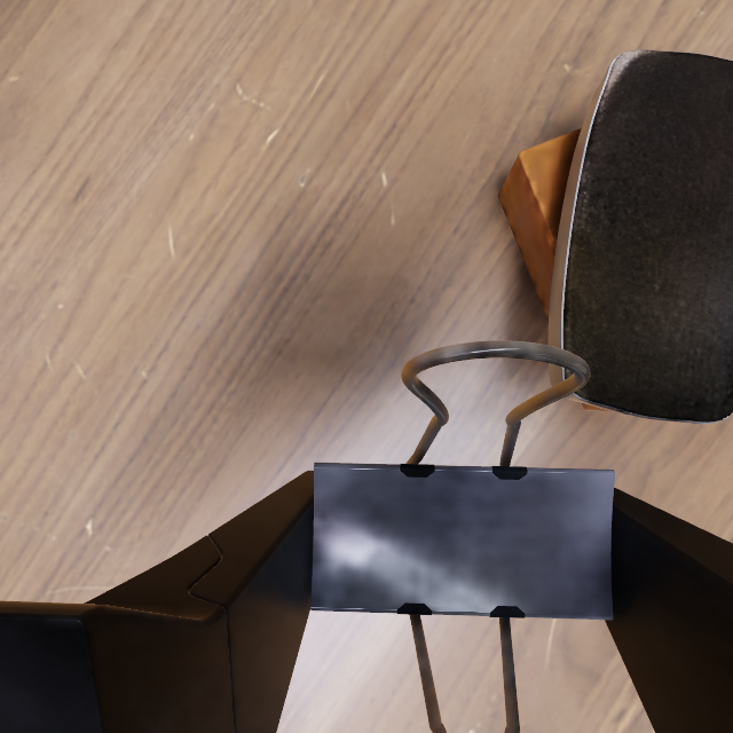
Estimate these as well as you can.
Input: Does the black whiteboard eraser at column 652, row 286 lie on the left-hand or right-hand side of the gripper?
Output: Right
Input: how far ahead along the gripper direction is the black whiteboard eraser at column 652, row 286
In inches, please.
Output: Around 2.5in
